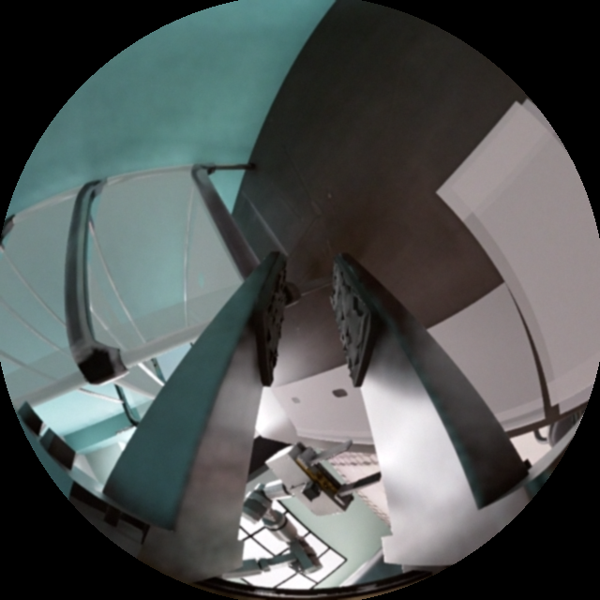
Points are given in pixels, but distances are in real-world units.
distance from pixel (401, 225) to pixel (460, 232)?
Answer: 6.4 cm
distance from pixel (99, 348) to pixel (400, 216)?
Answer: 29.9 cm
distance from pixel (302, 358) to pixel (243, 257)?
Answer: 26.7 cm
